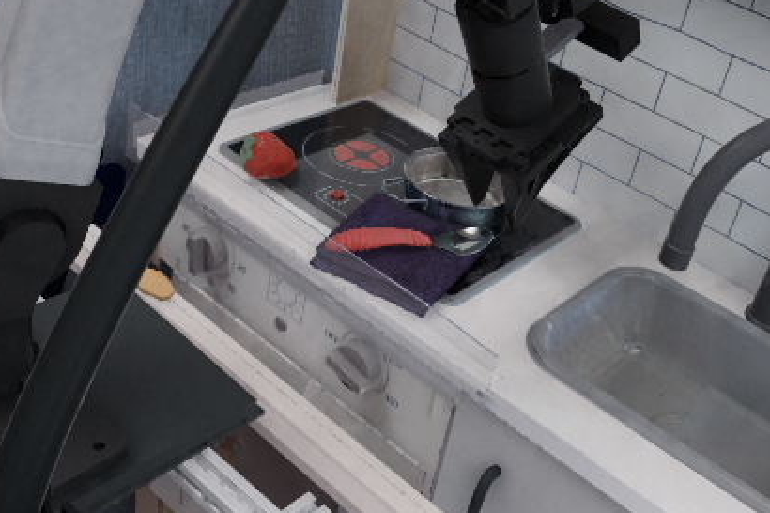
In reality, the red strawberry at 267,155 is 4.4 cm wide.
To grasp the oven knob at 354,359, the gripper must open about 4.1 cm.
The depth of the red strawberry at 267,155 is 79.1 cm.
